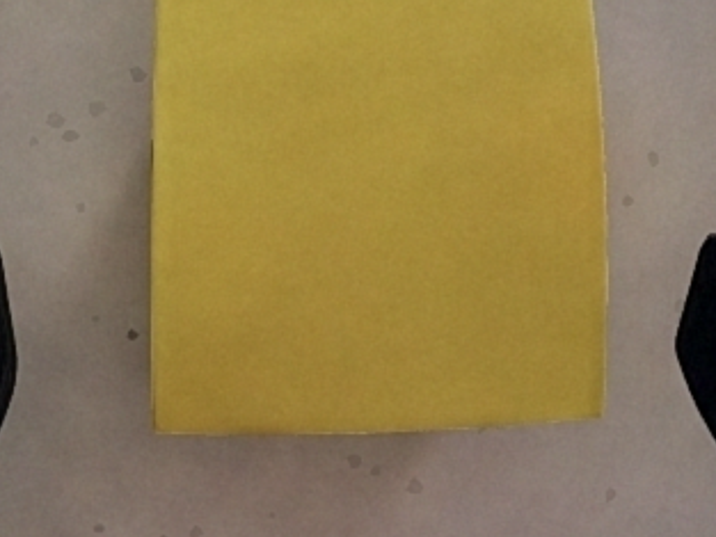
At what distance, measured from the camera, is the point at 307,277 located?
3.56 inches

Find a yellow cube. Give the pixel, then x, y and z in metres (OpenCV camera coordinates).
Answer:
(341, 183), at (-0.002, -0.010, 0.091)

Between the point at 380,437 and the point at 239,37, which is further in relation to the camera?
the point at 380,437

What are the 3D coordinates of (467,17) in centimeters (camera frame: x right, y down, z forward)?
(1.5, -3.2, 9.3)

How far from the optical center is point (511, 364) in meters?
0.094

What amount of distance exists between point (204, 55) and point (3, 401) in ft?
0.171

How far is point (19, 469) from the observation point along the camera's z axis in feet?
0.472

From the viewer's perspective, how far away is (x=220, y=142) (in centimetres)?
8.9

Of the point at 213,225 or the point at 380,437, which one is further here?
the point at 380,437

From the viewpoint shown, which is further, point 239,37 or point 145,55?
point 145,55

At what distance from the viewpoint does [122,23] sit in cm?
14.5

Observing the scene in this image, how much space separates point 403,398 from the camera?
9.2cm

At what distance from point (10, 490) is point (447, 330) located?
106 mm

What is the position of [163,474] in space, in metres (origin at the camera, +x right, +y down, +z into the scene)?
(-0.039, 0.043, 0.148)

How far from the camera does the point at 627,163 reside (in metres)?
0.160

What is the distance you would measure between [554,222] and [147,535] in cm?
10.7

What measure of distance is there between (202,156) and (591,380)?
0.058 metres

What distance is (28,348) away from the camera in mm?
144
